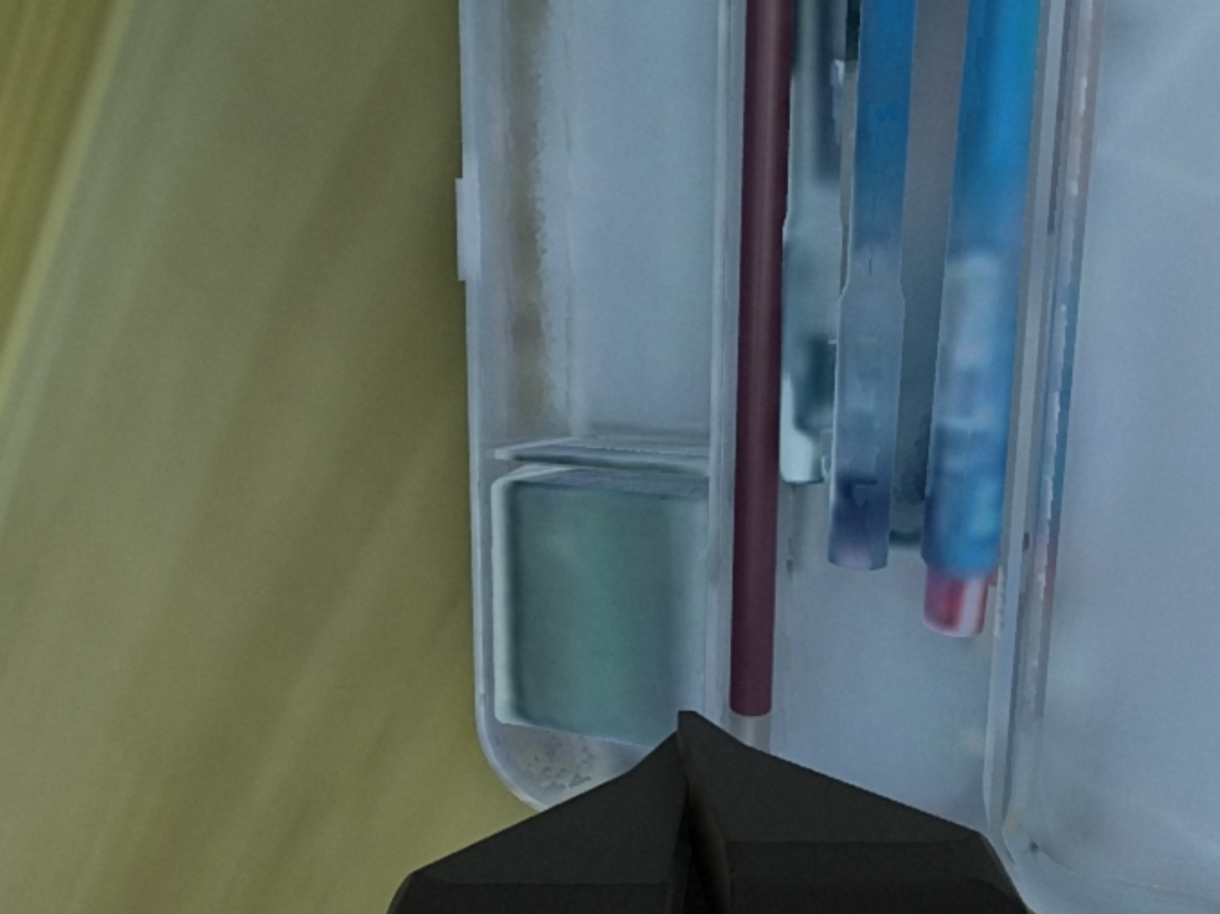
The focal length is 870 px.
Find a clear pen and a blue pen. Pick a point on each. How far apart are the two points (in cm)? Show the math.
Clear pen: at (812, 27), depth ≈ 12.8 cm
Blue pen: at (961, 411), depth ≈ 12.8 cm
Difference across the image ≈ 6.0 cm
Depth difference = 12.8 − 12.8 = 0.0 cm
Straight-line distance = √(difference across the image² + depth difference²) = √(6.0² + 0.0²) = 6.0 cm
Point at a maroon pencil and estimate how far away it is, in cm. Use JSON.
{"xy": [763, 333], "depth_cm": 13.8}
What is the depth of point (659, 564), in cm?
14.1
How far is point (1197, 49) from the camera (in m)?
0.117
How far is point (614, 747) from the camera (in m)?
0.164
